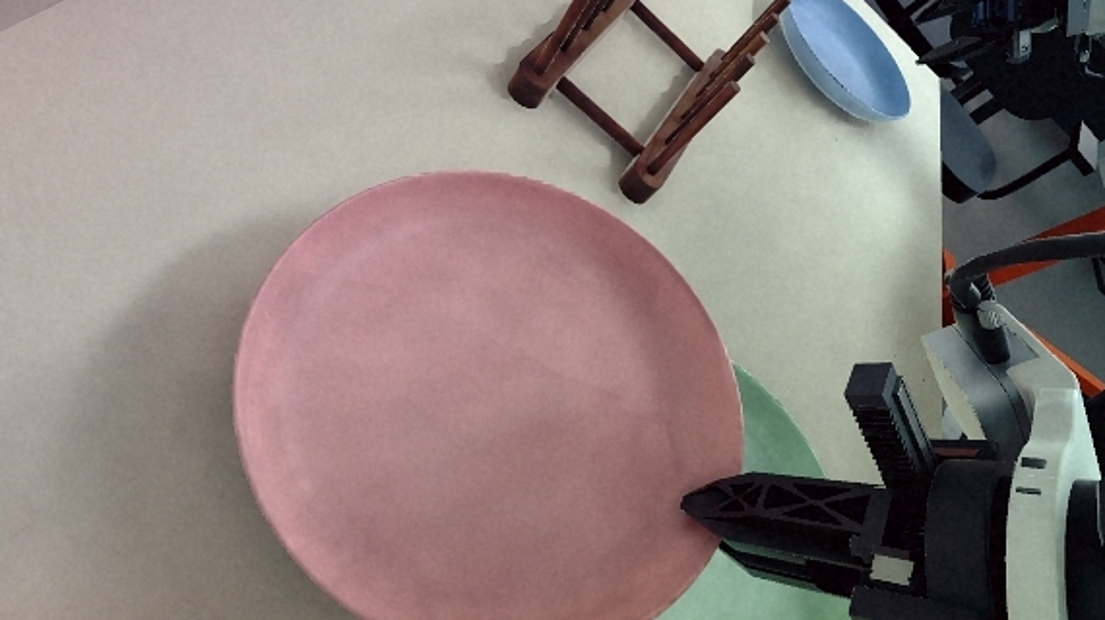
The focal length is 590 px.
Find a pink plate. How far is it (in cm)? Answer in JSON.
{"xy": [536, 500], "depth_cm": 22.3}
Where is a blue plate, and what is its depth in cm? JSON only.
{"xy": [848, 64], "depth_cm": 68.1}
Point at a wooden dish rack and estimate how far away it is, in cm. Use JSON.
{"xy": [646, 175], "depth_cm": 38.4}
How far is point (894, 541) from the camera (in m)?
0.170
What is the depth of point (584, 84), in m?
0.423
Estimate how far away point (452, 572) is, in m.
0.200
